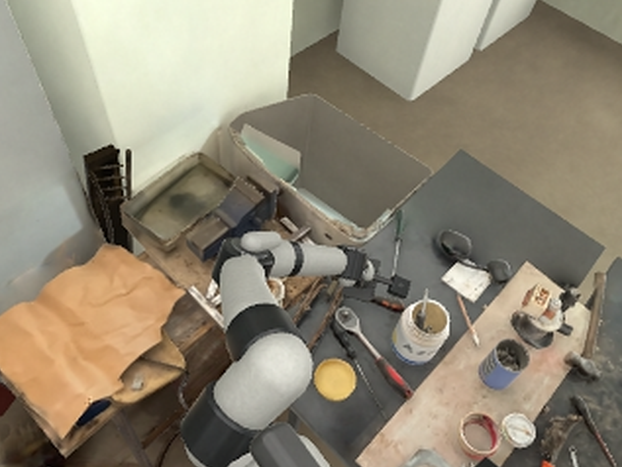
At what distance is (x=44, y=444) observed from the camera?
1.826 m

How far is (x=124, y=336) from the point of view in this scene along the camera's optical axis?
1.276 metres

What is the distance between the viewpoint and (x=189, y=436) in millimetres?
628

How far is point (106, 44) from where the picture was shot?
1.167m

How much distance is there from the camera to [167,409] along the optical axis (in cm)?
192.7

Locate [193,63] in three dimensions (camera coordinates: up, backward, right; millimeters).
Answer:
(436, -1398, -305)

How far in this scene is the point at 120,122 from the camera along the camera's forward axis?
1.345 m

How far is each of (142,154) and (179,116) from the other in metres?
0.144

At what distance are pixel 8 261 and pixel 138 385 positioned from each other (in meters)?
0.554

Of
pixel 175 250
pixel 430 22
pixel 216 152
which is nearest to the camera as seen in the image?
pixel 175 250

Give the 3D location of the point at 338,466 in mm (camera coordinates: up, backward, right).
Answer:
(-793, -1875, 90)

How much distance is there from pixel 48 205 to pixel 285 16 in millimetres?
831

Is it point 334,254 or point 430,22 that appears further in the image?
point 430,22

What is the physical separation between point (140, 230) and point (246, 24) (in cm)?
61.9

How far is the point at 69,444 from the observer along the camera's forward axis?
116.8 cm

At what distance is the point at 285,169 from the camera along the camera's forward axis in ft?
5.152

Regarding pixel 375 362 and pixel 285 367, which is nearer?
pixel 285 367
